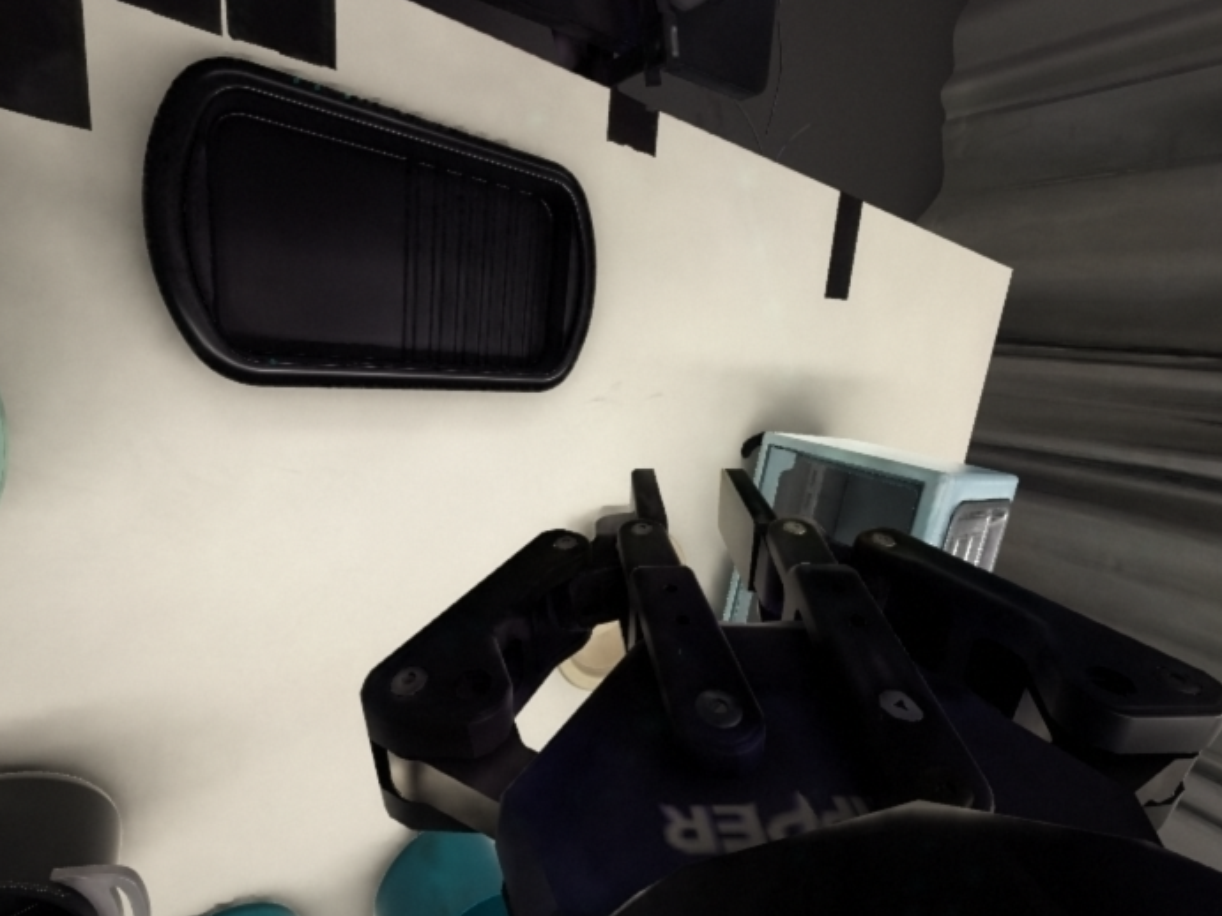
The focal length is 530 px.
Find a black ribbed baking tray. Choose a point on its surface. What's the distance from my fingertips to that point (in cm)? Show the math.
Where the fingertips would meet: at (685, 495), depth ≈ 17.3 cm
Black ribbed baking tray: at (361, 267), depth ≈ 32.3 cm
Ahead = object depth − fingertip depth = 32.3 − 17.3 = 15.0 cm
Right of the fingertips ≈ -16.9 cm
Down from the fingertips ≈ -12.6 cm
Total distance = √(ahead² + right² + down²) = √(15.0² + (-16.9)² + (-12.6)²) = 25.9 cm
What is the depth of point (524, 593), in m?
0.104
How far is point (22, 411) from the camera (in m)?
0.253
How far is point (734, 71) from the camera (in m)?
0.513
